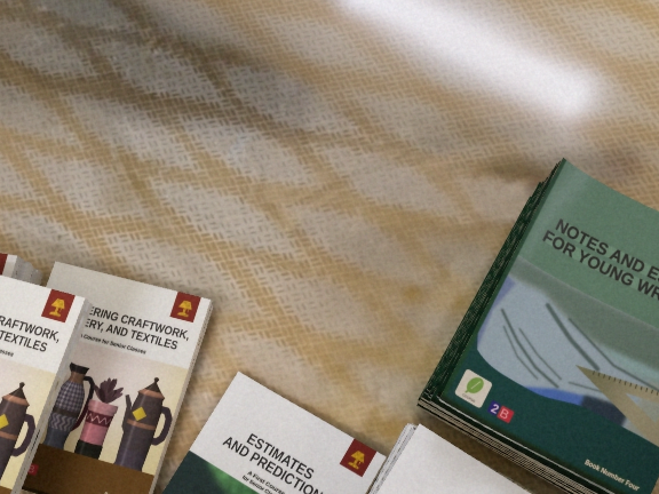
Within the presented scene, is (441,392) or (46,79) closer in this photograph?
(441,392)

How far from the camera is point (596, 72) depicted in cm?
128.7

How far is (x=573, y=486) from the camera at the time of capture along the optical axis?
107.3 centimetres

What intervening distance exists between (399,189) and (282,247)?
0.168m

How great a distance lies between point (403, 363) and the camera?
1206 mm

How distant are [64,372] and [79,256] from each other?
22.5 centimetres

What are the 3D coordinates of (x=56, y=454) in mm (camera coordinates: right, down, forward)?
(-325, 247, 1187)

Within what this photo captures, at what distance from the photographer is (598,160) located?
125.2 centimetres

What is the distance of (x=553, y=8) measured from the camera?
1.321 m

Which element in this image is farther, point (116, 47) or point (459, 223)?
point (116, 47)

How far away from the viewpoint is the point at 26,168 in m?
1.341

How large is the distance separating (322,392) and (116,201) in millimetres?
375

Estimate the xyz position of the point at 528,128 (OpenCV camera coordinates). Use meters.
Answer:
(0.255, -0.152, 1.276)

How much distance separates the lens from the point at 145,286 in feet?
4.065

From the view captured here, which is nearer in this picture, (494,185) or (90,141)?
(494,185)

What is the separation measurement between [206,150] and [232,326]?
0.798ft

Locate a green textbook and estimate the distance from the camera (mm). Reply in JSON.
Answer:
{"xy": [604, 396], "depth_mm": 941}

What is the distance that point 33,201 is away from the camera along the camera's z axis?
4.348ft
